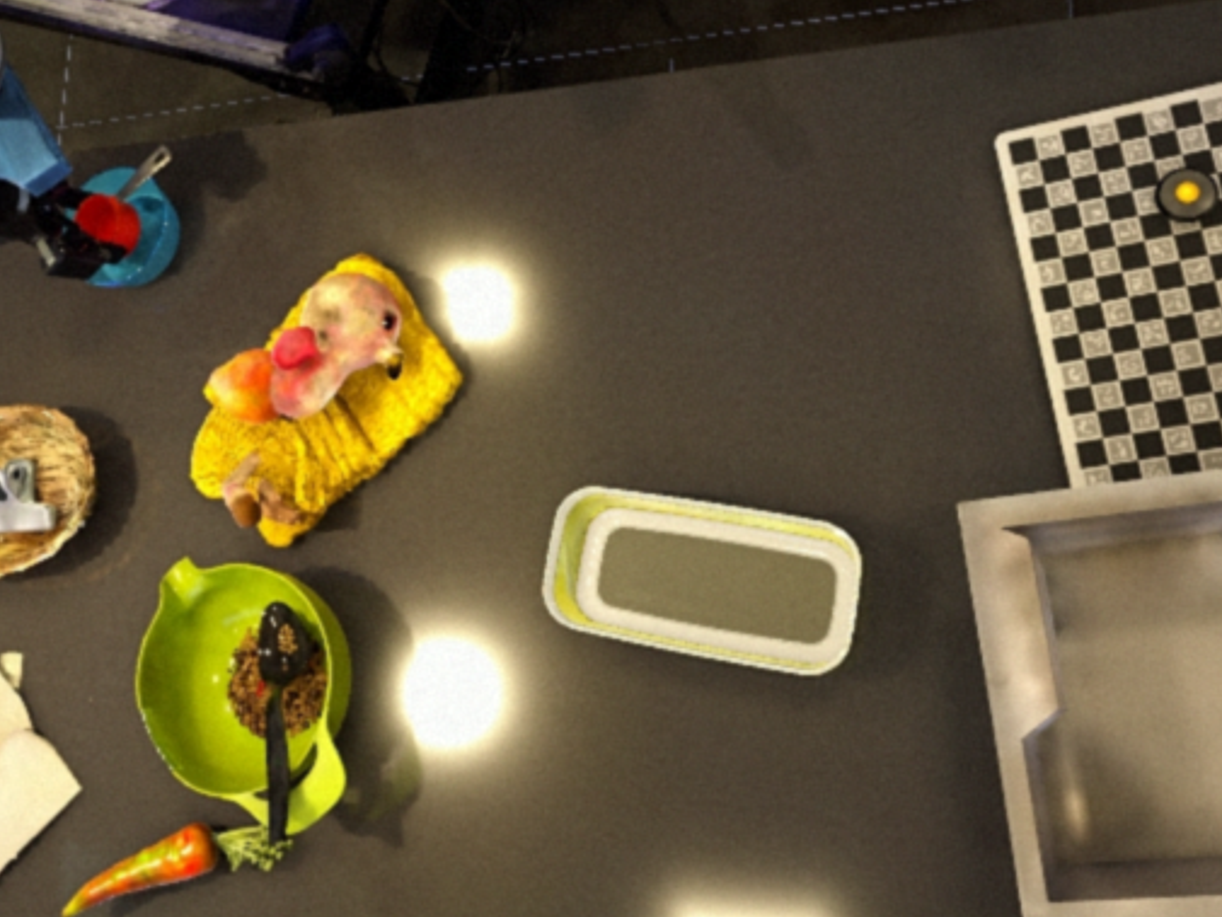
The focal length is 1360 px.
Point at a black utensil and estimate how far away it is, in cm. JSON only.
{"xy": [274, 630], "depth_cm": 119.9}
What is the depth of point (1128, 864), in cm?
91.5
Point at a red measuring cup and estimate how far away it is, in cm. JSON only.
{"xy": [102, 218], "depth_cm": 135.5}
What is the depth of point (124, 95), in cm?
261.2
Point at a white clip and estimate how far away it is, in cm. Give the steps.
Location: (13, 499)
Edge pixels: (11, 460), (15, 532)
Apparent span = √((15 - 11)² + (532 - 460)²) = 72 px
True span ≈ 7.3 cm
Depth = focal length · true span / apparent span = 1360 · 7.3 / 72 = 137.9 cm
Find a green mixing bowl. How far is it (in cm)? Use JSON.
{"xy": [199, 681], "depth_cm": 120.3}
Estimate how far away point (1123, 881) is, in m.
0.854
